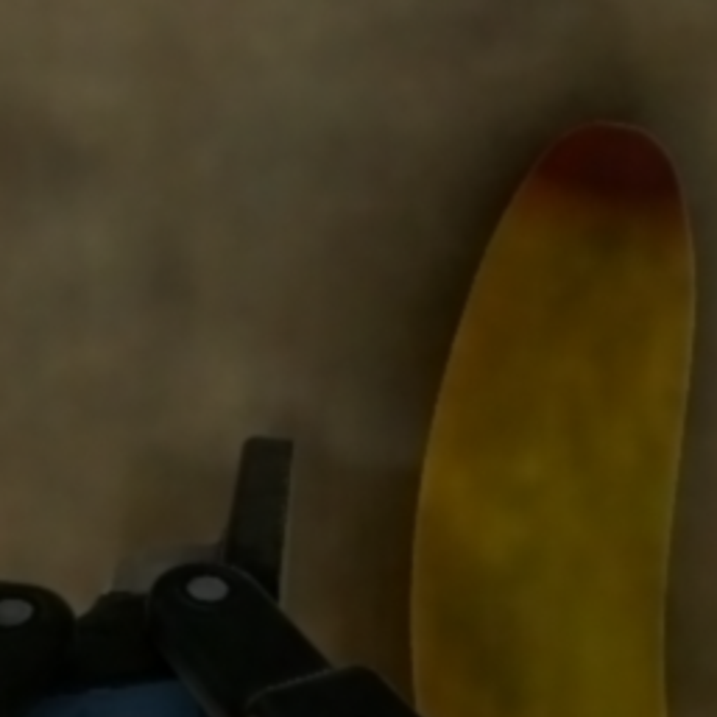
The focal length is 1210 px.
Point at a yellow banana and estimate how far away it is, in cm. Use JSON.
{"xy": [592, 511], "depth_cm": 15.0}
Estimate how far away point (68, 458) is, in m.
0.187
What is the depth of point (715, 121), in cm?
16.2
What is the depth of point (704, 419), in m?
0.180
